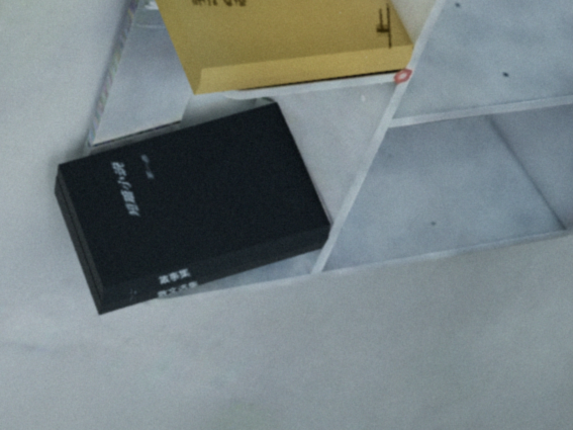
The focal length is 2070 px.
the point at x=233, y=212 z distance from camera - 6.3 feet
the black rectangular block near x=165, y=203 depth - 6.3 feet
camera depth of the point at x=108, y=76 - 6.2 feet
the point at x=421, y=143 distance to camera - 7.1 feet
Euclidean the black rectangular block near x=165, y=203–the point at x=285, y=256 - 0.4 feet
